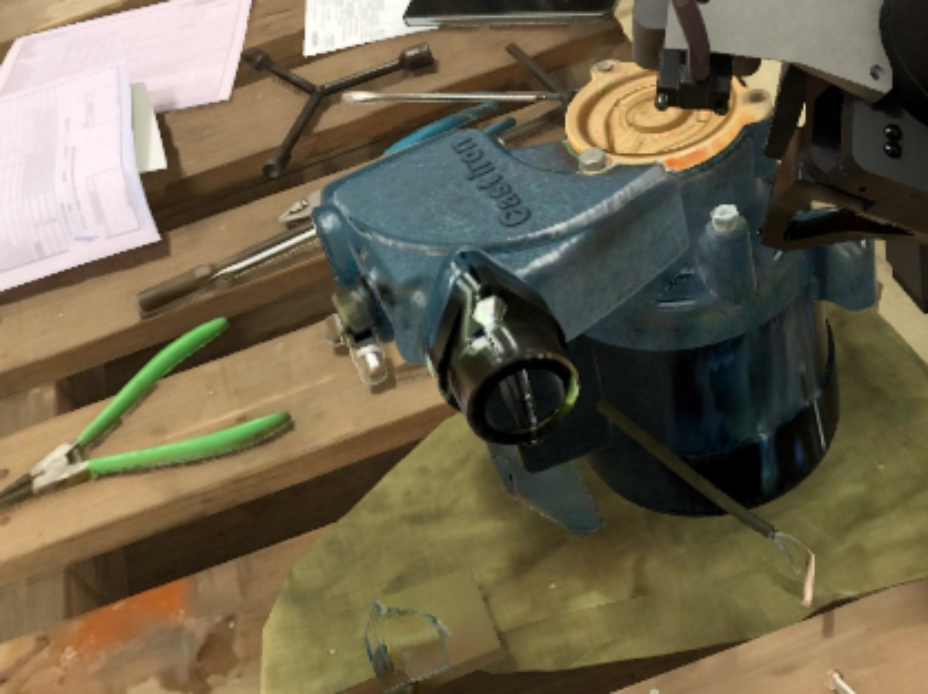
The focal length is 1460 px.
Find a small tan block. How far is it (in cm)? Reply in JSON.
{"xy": [401, 623], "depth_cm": 66.0}
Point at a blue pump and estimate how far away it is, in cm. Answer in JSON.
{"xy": [464, 274], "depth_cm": 52.4}
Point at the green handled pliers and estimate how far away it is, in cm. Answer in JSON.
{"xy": [63, 470], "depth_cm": 80.0}
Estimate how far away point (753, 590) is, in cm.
66.0
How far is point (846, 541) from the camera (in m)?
0.663
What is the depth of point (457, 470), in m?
0.736
